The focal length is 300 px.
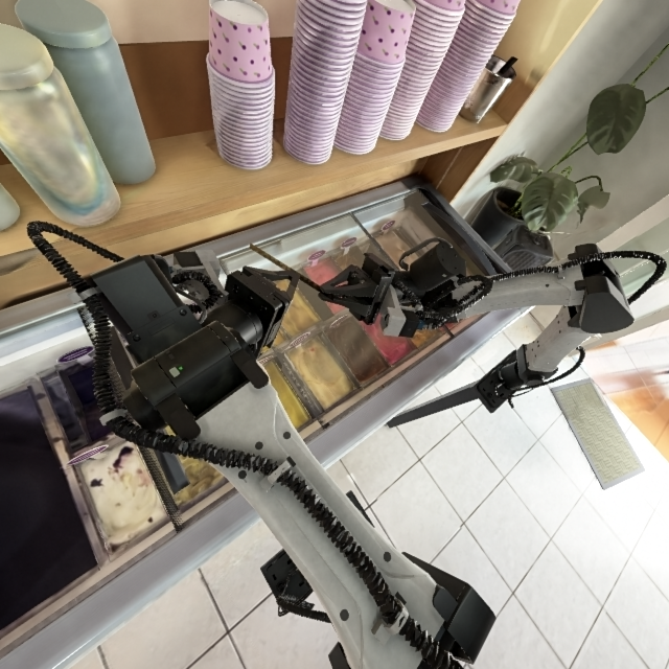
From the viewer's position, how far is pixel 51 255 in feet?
0.700

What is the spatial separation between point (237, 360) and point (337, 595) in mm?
149

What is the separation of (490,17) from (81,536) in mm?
1684

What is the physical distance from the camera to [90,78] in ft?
1.127

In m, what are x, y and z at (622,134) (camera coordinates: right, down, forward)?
(1.250, -0.869, 1.294)

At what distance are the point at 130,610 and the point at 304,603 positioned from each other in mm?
275

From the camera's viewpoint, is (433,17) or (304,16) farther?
(433,17)

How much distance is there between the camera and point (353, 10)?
0.402 meters

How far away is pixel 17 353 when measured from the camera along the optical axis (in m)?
0.630

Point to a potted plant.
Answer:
[614, 112]

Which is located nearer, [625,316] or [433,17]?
[625,316]

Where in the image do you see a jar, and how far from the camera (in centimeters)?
(26,116), 29.6 centimeters

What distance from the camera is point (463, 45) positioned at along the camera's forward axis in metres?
0.600

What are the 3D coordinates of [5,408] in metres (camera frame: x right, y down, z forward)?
(-0.816, 0.183, 0.740)

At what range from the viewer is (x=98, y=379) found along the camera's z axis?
198mm

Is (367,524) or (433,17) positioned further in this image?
(433,17)

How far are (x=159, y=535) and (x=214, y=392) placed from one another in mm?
597

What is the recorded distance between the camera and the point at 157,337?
0.235 metres

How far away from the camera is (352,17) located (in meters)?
0.404

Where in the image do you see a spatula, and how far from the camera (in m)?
(261, 253), 0.495 m
